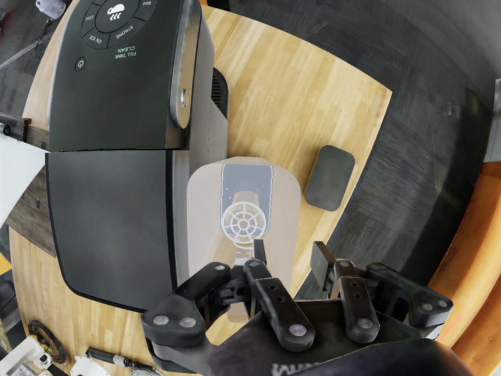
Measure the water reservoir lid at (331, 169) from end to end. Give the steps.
Real size ≈ 12.0 cm
Opposite edges: (318, 208), (339, 148)
Size in the image = √((339 - 318)² + (208 - 148)²) = 64 px
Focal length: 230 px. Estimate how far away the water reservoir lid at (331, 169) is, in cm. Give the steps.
Depth = focal length × real size / size in the image = 230 × 12.0 / 64 = 43.1 cm
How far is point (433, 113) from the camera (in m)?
1.12
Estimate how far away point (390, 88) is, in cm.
110.0
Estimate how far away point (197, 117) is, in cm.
18.0
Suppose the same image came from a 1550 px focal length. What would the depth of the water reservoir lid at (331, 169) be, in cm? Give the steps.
Depth = focal length × real size / size in the image = 1550 × 12.0 / 64 = 290.6 cm
